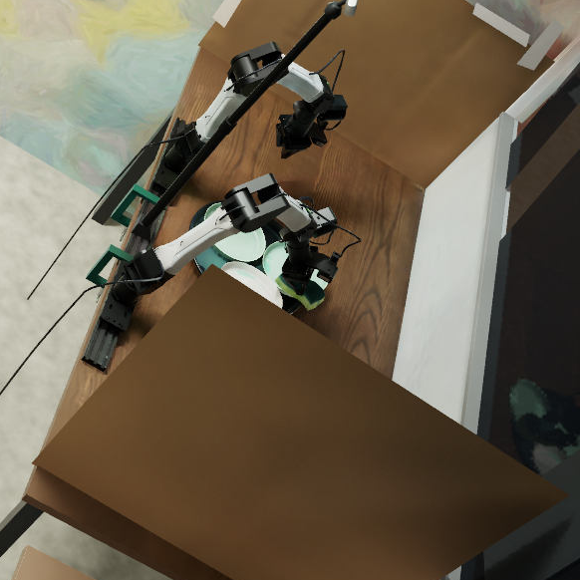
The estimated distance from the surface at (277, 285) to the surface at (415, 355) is 0.4 m.
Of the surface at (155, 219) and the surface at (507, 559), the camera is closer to the surface at (507, 559).
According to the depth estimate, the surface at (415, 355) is 3.8 m from the camera.
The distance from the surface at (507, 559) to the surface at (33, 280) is 2.0 m.
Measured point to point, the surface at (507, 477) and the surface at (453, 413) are 0.6 m apart.
